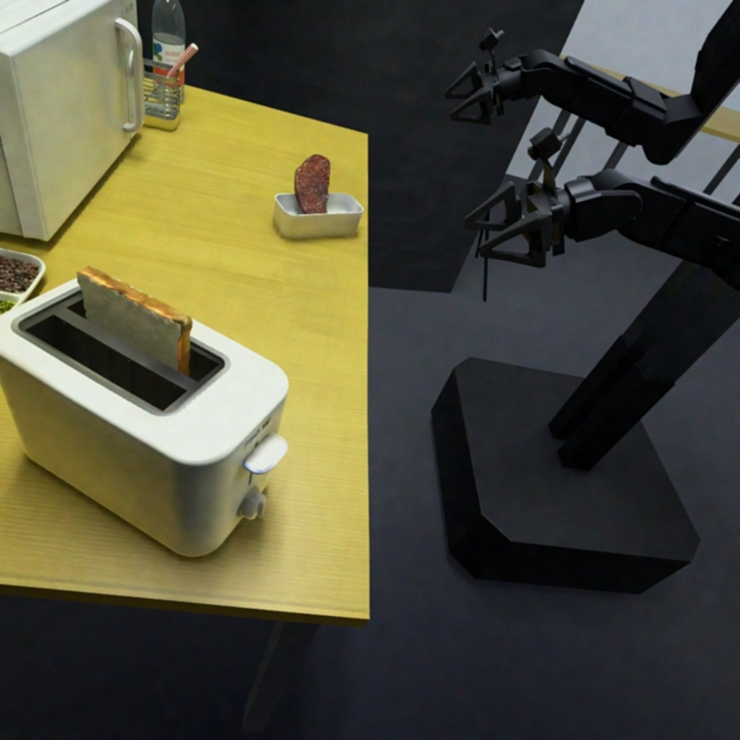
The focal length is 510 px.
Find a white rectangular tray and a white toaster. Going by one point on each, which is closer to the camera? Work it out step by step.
White rectangular tray: at (345, 206), depth ≈ 96.7 cm
White toaster: at (212, 470), depth ≈ 37.6 cm
Comparison: 37.6 < 96.7
Answer: white toaster
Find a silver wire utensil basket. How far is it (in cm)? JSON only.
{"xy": [157, 116], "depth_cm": 105.3}
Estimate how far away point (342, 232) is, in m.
0.932
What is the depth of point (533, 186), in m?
0.673
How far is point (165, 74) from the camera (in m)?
1.091
